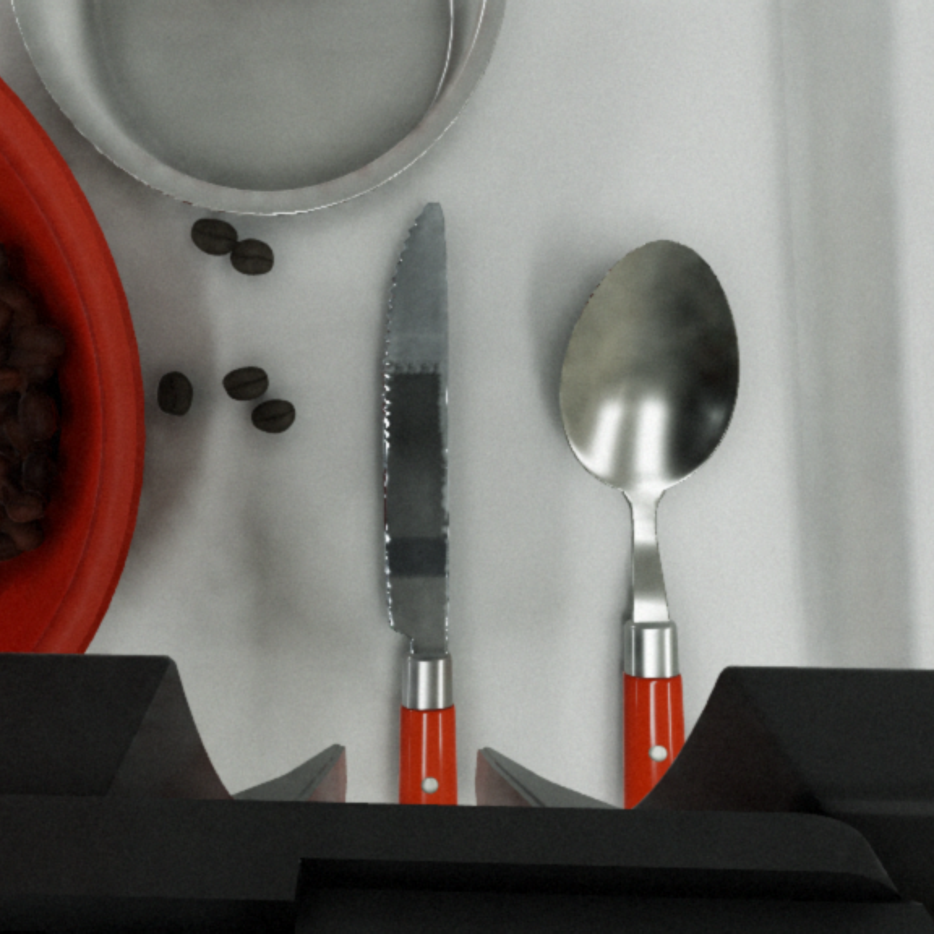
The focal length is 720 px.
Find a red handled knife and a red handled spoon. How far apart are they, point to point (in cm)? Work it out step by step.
Red handled knife: at (422, 706), depth ≈ 18.3 cm
Red handled spoon: at (634, 367), depth ≈ 17.5 cm
Gap in the image plane ≈ 10.0 cm
Depth gap = 18.3 - 17.5 = 0.8 cm
Straight-line distance = √(gap in the image plane² + depth gap²) = √(10.0² + 0.8²) = 10.0 cm
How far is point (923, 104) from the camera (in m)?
0.151
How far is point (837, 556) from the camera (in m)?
0.181
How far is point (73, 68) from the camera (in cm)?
15.1
